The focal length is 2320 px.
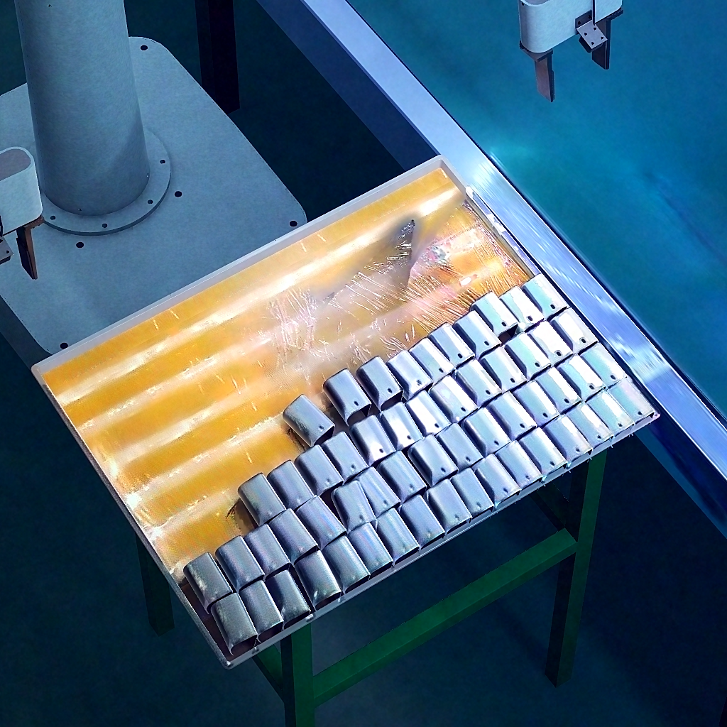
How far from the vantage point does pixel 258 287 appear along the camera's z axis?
3196 mm

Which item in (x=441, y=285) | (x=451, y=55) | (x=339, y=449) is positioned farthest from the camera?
(x=451, y=55)

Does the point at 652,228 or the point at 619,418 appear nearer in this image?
the point at 619,418

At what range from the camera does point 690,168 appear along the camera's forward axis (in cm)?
332.6

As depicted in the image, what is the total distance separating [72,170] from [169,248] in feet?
0.659

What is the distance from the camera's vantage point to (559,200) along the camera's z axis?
3293 mm

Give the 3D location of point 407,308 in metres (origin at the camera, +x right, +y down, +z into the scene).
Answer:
(0.061, -0.075, 3.176)

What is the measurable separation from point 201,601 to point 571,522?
2.142ft

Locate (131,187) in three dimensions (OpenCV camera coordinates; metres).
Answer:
(-0.377, -0.286, 3.777)

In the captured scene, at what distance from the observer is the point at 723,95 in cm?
340.5

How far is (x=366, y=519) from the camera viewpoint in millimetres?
2944

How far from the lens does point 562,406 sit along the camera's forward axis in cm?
304.7

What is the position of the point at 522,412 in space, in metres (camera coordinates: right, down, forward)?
(0.207, 0.065, 3.036)

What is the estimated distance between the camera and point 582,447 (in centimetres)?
300.5

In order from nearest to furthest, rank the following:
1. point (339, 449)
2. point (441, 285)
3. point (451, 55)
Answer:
1. point (339, 449)
2. point (441, 285)
3. point (451, 55)

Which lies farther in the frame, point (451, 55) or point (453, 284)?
point (451, 55)

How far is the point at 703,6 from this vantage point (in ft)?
11.508

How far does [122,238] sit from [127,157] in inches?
5.47

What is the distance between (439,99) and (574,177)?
0.241 m

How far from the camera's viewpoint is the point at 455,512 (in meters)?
2.951

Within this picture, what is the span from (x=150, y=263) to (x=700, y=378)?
1.029 meters

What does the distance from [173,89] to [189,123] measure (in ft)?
0.269
